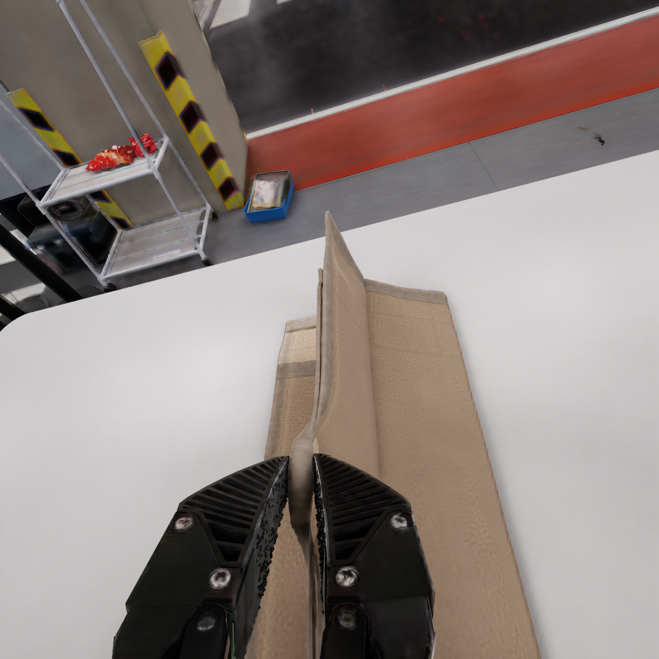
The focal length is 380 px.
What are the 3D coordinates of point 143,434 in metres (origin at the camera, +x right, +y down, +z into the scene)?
(-0.173, 0.098, 0.357)

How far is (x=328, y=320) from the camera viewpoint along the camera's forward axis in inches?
8.70

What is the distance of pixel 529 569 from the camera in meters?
0.23

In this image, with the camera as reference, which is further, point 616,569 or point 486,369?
point 486,369

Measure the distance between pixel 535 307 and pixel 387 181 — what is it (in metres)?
1.75

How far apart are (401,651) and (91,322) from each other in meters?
0.51

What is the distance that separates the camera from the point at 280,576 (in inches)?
9.91

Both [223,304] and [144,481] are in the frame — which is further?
[223,304]

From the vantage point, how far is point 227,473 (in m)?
0.31

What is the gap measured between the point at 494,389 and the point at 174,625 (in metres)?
0.28

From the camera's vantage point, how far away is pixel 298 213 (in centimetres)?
194.6

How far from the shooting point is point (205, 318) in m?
0.43

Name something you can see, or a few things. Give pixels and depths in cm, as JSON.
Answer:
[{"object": "rack", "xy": [181, 244], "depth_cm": 188.7}, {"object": "black bar", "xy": [26, 257], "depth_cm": 164.0}, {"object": "blue bin", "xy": [271, 207], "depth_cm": 193.4}, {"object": "snack bag", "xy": [105, 161], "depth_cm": 162.7}]

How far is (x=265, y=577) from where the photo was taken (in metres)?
0.12

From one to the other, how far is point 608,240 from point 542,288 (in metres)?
0.09

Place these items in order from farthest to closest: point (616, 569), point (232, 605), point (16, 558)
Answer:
point (16, 558), point (616, 569), point (232, 605)

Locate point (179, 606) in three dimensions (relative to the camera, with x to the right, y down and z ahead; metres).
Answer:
(-0.033, 0.062, 0.085)

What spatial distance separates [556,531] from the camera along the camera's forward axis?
0.780 ft
